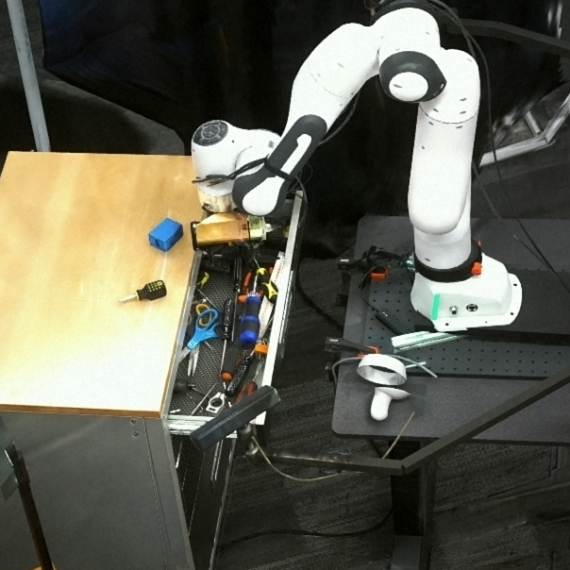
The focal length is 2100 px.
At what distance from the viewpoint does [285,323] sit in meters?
4.260

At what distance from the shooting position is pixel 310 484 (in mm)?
4976

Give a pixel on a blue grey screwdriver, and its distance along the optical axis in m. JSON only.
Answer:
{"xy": [246, 331], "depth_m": 4.242}

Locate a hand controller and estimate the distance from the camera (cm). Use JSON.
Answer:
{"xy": [381, 361], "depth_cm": 409.4}

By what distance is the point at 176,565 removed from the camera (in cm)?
437.7

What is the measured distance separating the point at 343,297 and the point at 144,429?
23.40 inches

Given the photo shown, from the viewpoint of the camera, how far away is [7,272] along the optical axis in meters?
4.303

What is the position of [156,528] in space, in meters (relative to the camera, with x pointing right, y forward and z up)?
(-0.262, 4.288, -0.495)

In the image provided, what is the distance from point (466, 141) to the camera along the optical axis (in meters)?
3.877

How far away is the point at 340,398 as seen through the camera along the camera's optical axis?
4158mm

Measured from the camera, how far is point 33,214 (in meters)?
4.413

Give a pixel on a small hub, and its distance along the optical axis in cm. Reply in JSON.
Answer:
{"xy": [398, 330], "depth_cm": 423.7}

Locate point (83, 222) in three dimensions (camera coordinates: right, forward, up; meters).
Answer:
(-0.420, 4.385, 0.131)

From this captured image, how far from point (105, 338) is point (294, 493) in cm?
97.2

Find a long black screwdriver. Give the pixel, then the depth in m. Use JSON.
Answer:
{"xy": [227, 310], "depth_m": 4.304}

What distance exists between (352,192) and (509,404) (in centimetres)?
177.1

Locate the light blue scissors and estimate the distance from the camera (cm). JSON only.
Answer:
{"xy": [200, 334], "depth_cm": 427.5}

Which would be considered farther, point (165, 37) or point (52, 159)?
point (165, 37)

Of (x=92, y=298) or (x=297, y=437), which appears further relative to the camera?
(x=297, y=437)

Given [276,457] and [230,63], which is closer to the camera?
[276,457]

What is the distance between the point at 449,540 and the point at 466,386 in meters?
0.782

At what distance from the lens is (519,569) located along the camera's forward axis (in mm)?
4758
